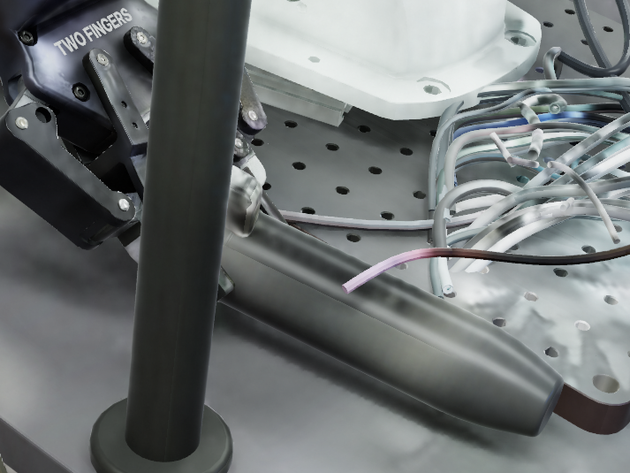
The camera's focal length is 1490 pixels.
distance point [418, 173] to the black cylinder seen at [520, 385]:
6.9 inches.
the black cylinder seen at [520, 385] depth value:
21.3 inches.
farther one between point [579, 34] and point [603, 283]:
Point [579, 34].
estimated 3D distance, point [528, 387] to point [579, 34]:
13.7 inches.
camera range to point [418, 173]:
27.2 inches.
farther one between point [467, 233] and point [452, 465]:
Point [467, 233].
